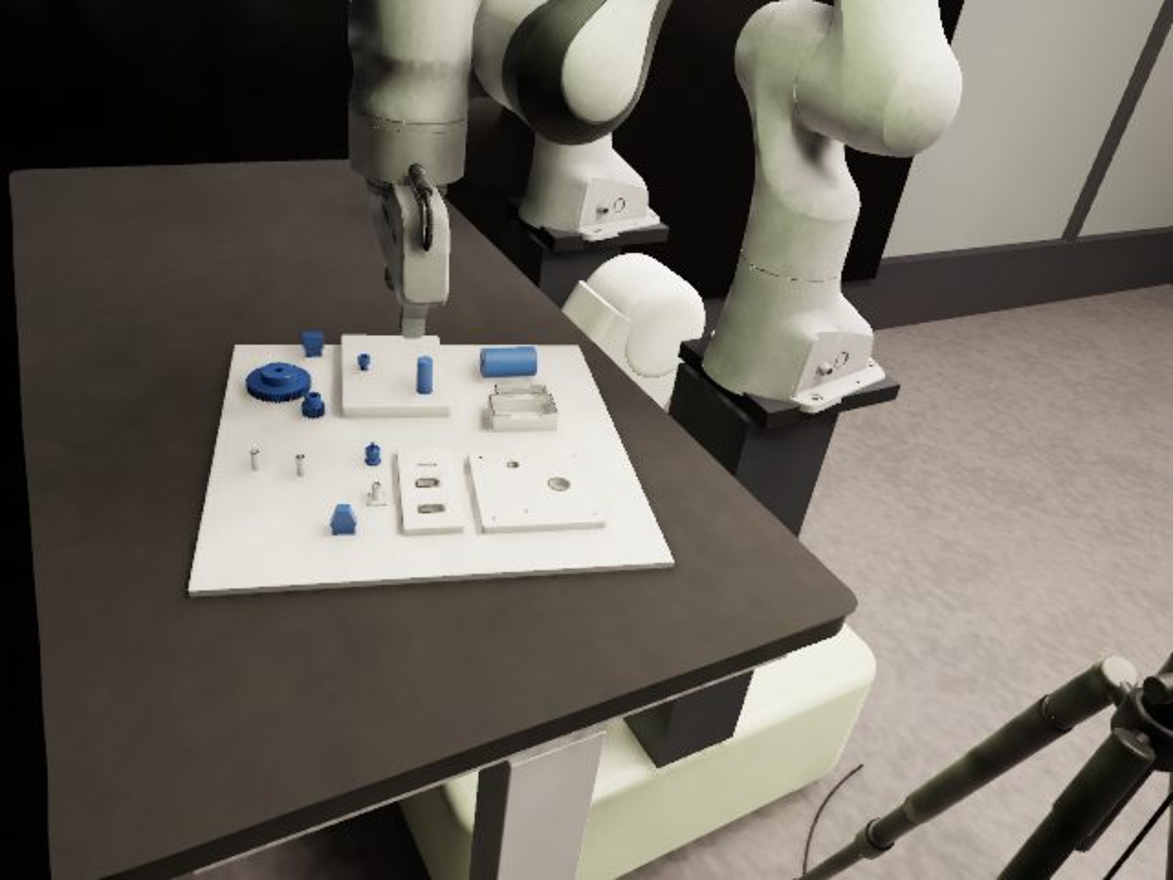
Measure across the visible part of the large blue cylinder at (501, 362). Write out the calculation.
Real span ≈ 6.1 cm
Edges: (480, 362), (537, 362)
Span in pixels = 537 - 480 = 57 px
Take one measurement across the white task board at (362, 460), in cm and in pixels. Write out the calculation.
Real span ≈ 38.5 cm
Edges: (210, 470), (622, 444)
Span in pixels = √((622 - 210)² + (470 - 444)²) = 413 px
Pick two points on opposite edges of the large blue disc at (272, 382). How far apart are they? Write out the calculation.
Real span ≈ 6.3 cm
Edges: (245, 382), (311, 382)
Span in pixels = 311 - 245 = 66 px
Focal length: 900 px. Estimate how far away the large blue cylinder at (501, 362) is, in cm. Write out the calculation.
Distance = focal length × real span / span in pixels = 900 × 6.1 / 57 = 96.3 cm
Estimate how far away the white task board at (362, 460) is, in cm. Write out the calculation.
Distance = focal length × real span / span in pixels = 900 × 38.5 / 413 = 83.9 cm
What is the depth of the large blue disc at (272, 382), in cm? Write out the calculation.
Distance = focal length × real span / span in pixels = 900 × 6.3 / 66 = 85.9 cm
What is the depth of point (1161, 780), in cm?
185.1
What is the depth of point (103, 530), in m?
0.723
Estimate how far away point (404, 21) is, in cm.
60.8
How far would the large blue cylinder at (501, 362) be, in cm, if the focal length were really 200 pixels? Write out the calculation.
Distance = focal length × real span / span in pixels = 200 × 6.1 / 57 = 21.4 cm
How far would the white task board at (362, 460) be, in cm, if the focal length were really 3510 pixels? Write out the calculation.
Distance = focal length × real span / span in pixels = 3510 × 38.5 / 413 = 327.2 cm
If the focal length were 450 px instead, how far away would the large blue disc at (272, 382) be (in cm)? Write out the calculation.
Distance = focal length × real span / span in pixels = 450 × 6.3 / 66 = 43.0 cm
